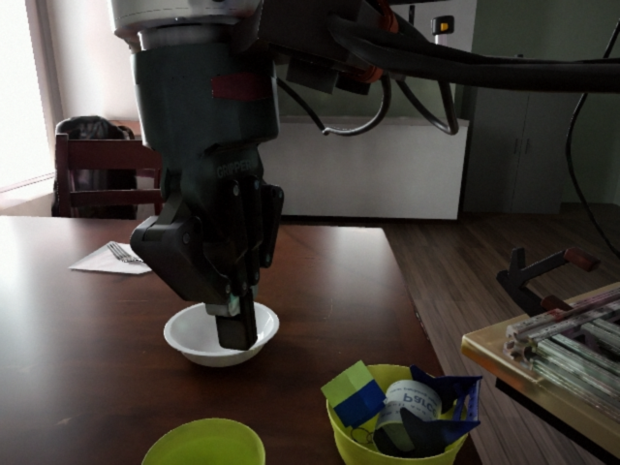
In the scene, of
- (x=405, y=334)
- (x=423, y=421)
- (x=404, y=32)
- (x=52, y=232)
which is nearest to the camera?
(x=404, y=32)

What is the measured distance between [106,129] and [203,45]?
1.93m

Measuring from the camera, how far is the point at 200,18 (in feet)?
0.64

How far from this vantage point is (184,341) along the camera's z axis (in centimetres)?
54.1

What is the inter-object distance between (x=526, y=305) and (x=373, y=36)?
1.827 feet

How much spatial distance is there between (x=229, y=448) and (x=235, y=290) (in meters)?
0.13

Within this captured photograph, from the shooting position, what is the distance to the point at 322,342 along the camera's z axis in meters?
0.56

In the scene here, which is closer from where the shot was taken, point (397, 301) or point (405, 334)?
point (405, 334)

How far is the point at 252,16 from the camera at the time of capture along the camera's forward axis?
0.629 ft

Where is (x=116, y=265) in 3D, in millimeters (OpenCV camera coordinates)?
(-350, 60, 793)

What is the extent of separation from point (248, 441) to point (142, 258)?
162mm

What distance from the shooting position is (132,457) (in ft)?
1.24

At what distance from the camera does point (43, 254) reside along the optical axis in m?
0.85

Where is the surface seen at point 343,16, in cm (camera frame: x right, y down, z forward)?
(1.2, -7.5, 15.2)

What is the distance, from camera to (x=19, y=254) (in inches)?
33.48

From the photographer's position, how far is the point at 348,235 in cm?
99.9

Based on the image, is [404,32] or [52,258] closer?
[404,32]
